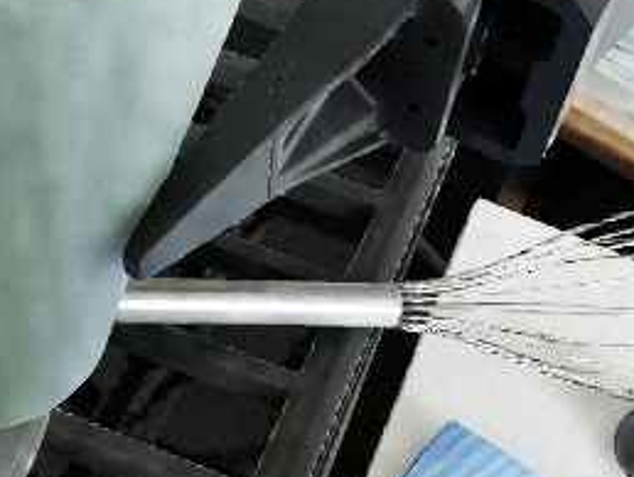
Query: Which is nearer to the camera, would you say: the surface at (148, 67) or the surface at (170, 286)?
Result: surface at (148, 67)
Query: what is distance between the surface at (148, 67) and the metal whisk at (355, 296)
I need it in centimetres. Just the number.
Result: 29.7
Query: How far from the camera would you say the metal whisk at (355, 296) is, in centimetres? Just the number.
Result: 51.9
Query: please estimate depth for the surface at (111, 271)
I need it in centimetres. Just the number.
Result: 28.1
Query: Which is nearer in depth, the surface at (549, 170) or the surface at (101, 151)?
Result: surface at (101, 151)
Query: What's the range from the camera to the surface at (556, 318), in centimetres? Just the number.
Result: 60.6
